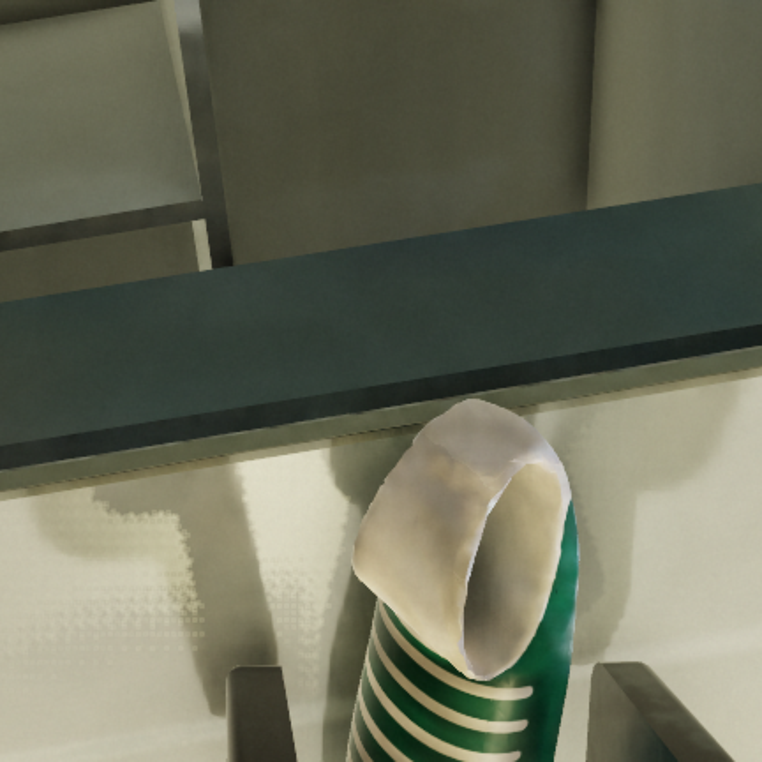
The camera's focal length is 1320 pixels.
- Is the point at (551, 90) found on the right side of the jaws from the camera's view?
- Yes.
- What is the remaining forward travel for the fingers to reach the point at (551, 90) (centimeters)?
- Around 10.9 cm forward.
